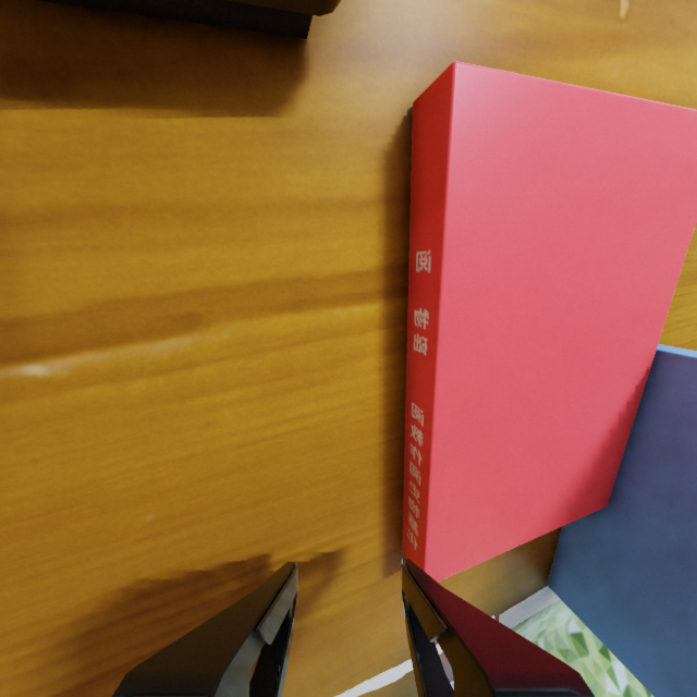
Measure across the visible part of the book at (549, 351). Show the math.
Real span ≈ 23.9 cm
Opposite edges: (545, 533), (556, 81)
Span in pixels = √((556 − 545)² + (533 − 81)²) = 452 px
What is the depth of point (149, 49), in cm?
8.1
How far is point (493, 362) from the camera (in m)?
0.13
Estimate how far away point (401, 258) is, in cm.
12.5
